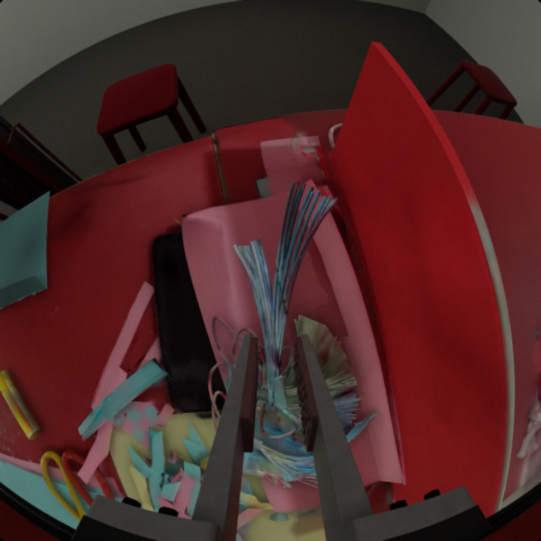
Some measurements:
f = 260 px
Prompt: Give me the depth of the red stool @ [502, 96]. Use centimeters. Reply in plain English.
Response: In this image, the depth of the red stool @ [502, 96] is roughly 70.9cm.

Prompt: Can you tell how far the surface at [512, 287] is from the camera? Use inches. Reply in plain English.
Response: From the lens, the surface at [512, 287] is about 9.0in away.

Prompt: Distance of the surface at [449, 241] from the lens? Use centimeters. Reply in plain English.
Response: Along the camera's viewing axis, the surface at [449, 241] is 10.6cm out.

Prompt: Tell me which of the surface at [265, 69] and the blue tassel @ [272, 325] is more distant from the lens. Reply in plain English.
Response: For the surface at [265, 69] versus the blue tassel @ [272, 325], the deeper object is the surface at [265, 69].

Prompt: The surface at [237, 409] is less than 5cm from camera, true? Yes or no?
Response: no

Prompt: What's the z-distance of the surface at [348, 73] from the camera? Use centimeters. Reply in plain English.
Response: The distance between the lens and the surface at [348, 73] is 124.4cm.

